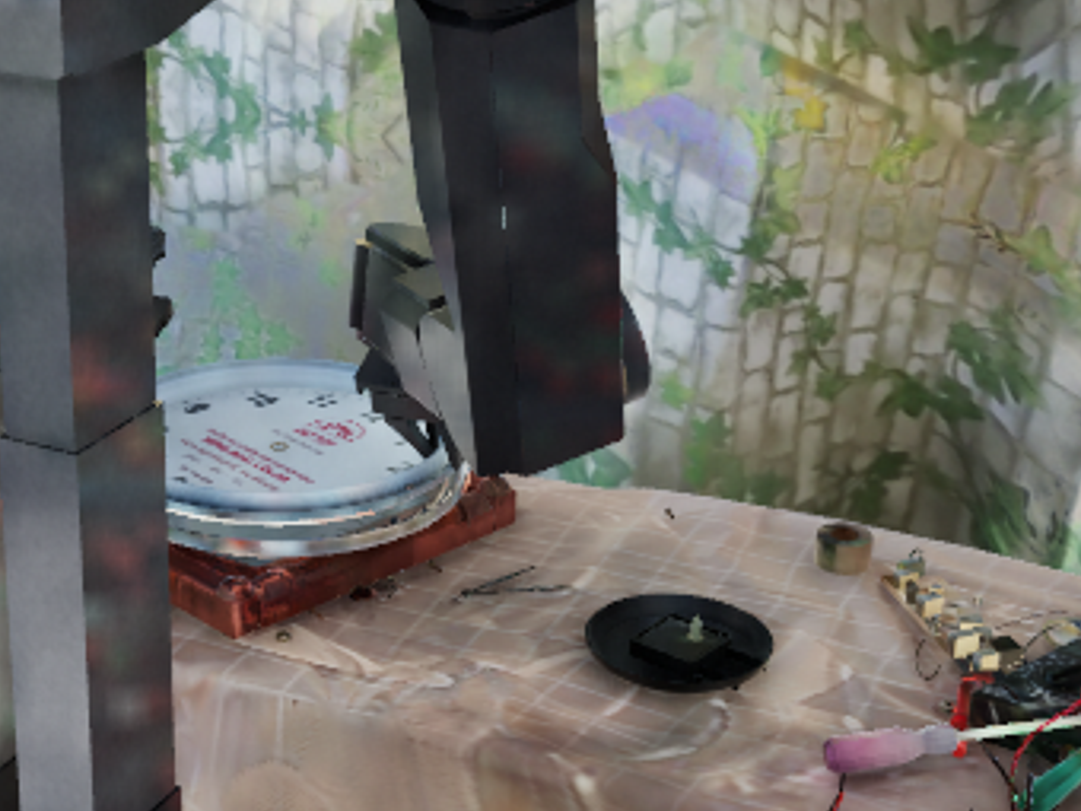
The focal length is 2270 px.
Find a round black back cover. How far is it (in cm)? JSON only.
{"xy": [634, 666], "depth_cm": 155.0}
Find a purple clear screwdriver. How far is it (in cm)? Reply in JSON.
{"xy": [939, 742], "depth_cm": 141.7}
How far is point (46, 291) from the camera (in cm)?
103.7
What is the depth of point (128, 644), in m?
1.13
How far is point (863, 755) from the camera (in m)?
1.42
